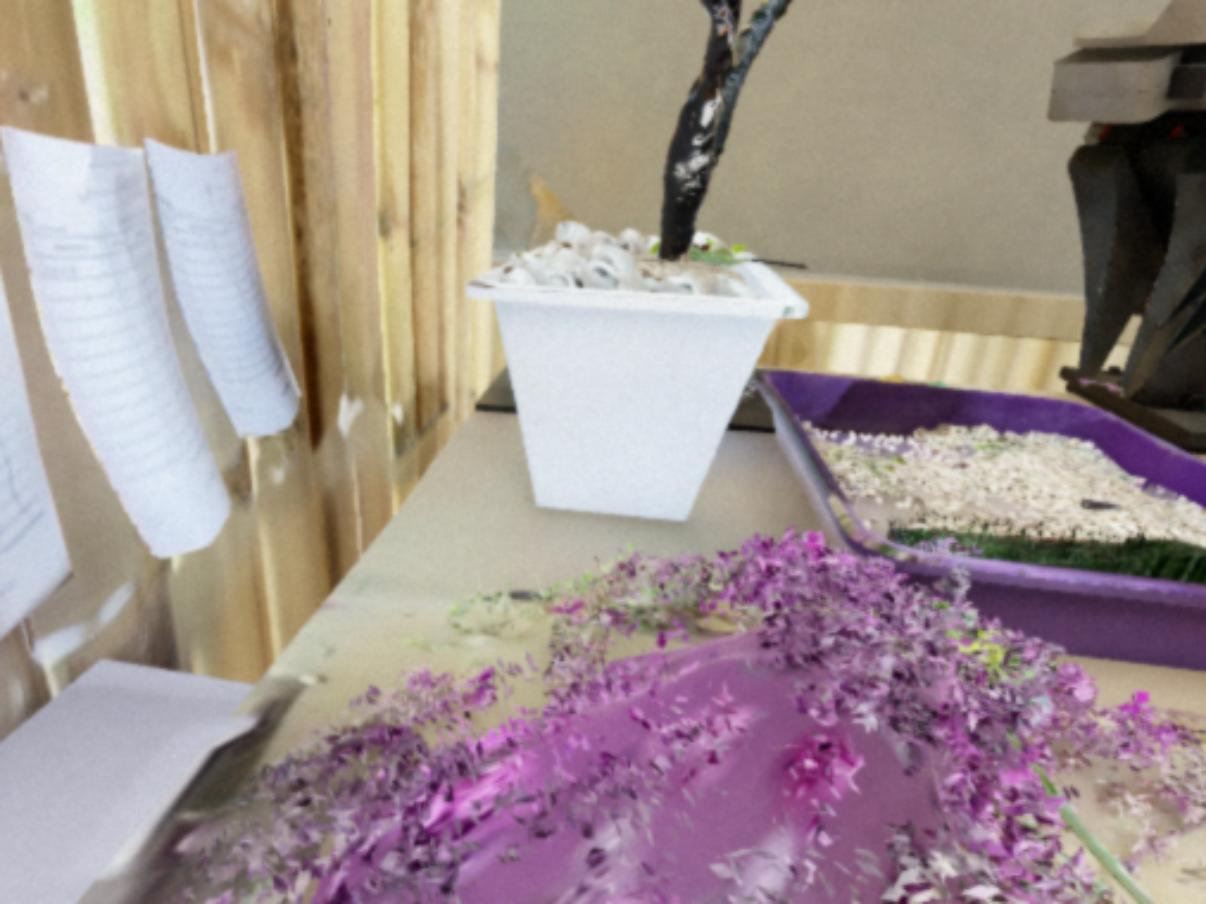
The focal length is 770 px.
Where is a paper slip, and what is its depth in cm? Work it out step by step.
Position in the image: (203, 265)
Edges: (186, 149), (262, 434)
Span in the image = sqrt((262 - 186)^2 + (434 - 149)^2) = 295 px
Physical span ≈ 12.6 cm
Distance from the camera = focal length * physical span / span in the image = 770 * 12.6 / 295 = 32.9 cm
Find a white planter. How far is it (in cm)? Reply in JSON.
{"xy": [593, 358], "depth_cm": 36.2}
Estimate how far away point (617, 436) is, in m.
0.384
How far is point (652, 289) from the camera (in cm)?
35.3
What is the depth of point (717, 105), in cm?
37.8
